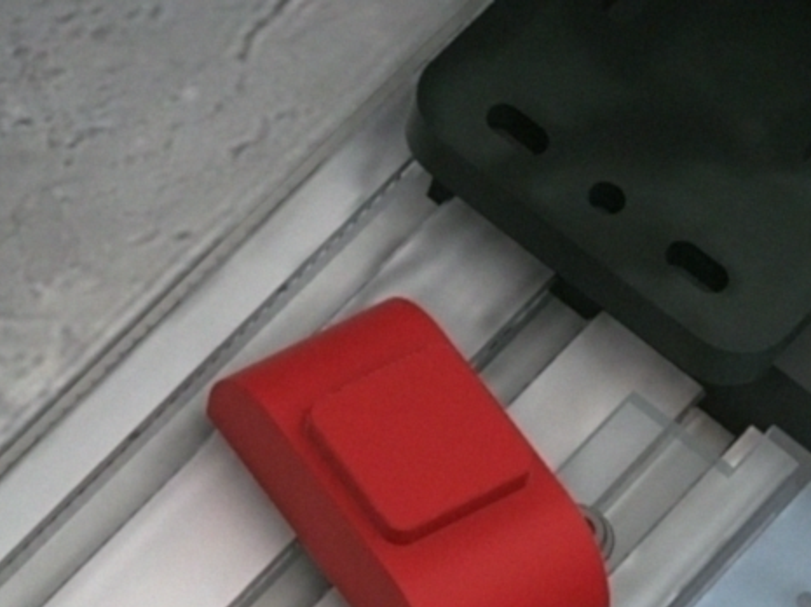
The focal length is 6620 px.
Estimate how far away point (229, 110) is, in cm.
104.4
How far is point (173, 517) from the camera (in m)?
1.009
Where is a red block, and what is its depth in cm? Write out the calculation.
Location: (353, 403)
Endpoints: (322, 571), (517, 425)
Apparent size = √((517 - 322)² + (571 - 425)²) = 244 px
Physical size ≈ 3.8 cm
Depth = focal length · physical size / apparent size = 6620 · 3.8 / 244 = 103.1 cm
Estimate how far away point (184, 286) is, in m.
1.032
